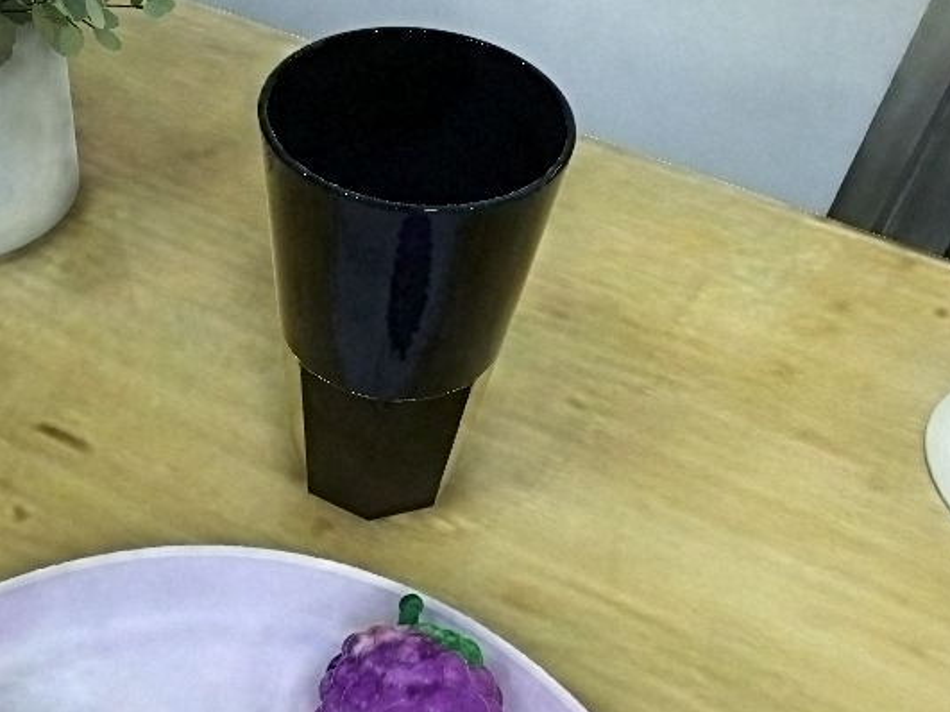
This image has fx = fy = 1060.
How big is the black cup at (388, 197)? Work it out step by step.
Real size ≈ 12.6 cm
Endpoints: (296, 454), (449, 32)
Size in the image = sqrt((449 - 296)^2 + (454 - 32)^2) = 449 px
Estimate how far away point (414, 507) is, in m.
0.32
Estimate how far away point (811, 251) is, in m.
0.42
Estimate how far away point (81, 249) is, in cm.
39.4
